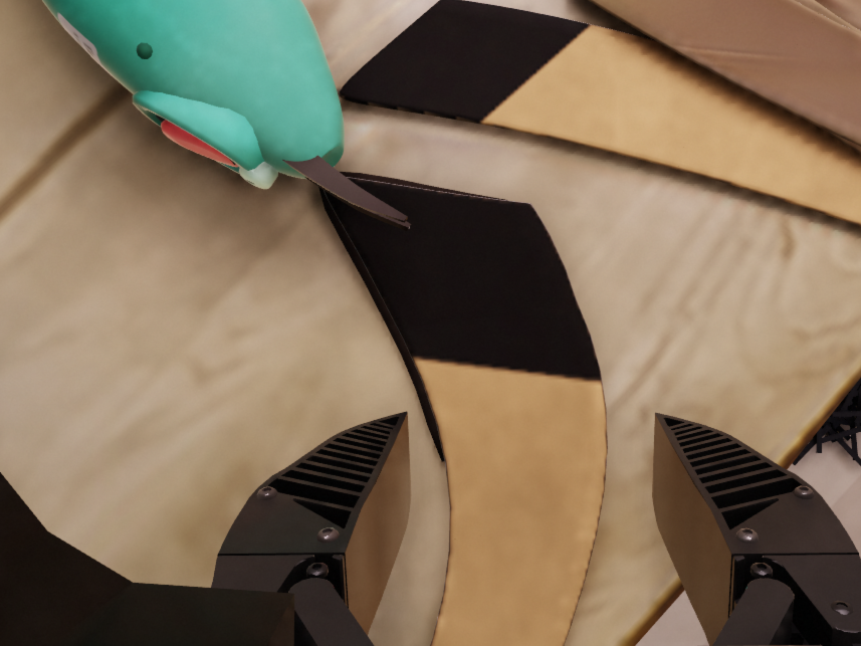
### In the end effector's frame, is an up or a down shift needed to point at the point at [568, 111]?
Up.

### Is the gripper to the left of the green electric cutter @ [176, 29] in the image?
Nope.

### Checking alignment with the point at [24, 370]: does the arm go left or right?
Left.

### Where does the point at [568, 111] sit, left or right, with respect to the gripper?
Right.

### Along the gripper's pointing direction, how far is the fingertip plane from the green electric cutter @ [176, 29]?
18 mm.

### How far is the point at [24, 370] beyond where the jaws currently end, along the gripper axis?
23 mm.

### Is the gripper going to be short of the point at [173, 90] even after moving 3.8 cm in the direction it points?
Nope.

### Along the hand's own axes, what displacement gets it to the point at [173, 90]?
Left: 91 mm, up: 91 mm and forward: 17 mm.

